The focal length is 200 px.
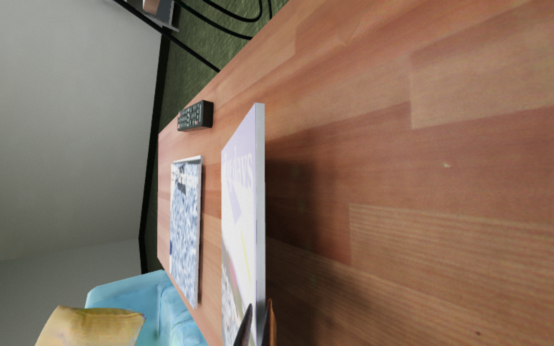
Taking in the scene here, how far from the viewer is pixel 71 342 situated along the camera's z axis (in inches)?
22.40

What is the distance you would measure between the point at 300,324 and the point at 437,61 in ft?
0.69

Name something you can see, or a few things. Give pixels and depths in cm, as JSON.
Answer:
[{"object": "black remote control", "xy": [195, 122], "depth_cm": 33.6}, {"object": "magazine", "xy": [181, 255], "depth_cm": 42.0}]

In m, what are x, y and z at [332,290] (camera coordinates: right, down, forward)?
(0.042, 0.088, 0.147)

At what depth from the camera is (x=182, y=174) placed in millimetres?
420

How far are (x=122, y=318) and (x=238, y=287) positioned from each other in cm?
72.1

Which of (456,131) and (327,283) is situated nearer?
(456,131)

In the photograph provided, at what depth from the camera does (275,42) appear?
204mm

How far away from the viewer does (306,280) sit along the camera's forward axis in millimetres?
166

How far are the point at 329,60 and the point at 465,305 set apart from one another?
0.17m

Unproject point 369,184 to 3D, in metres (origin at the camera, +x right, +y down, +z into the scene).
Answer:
(0.060, 0.007, 0.127)

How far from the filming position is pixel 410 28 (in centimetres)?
11.0

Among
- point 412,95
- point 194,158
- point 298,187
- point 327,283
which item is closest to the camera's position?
point 412,95

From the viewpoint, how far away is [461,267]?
0.305 ft

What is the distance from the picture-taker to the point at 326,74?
0.15 m

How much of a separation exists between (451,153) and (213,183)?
29.6cm

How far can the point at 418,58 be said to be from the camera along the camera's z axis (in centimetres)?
10.7

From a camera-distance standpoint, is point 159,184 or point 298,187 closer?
point 298,187
